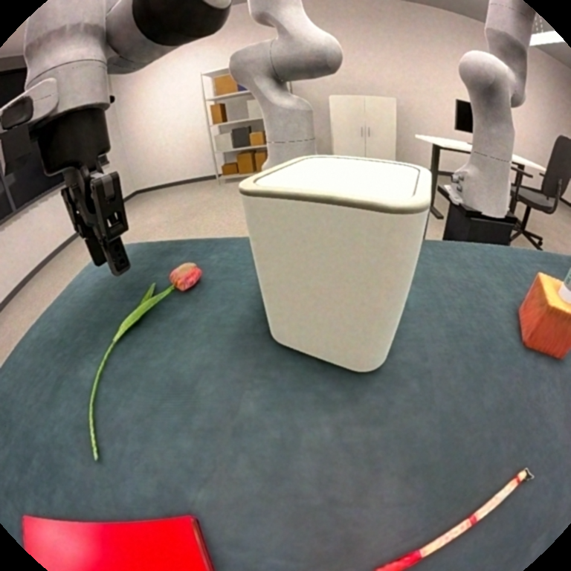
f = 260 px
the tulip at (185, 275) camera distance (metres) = 0.336
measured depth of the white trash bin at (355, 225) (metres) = 0.139
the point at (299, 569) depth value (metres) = 0.094
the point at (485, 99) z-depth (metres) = 0.313
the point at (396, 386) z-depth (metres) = 0.206
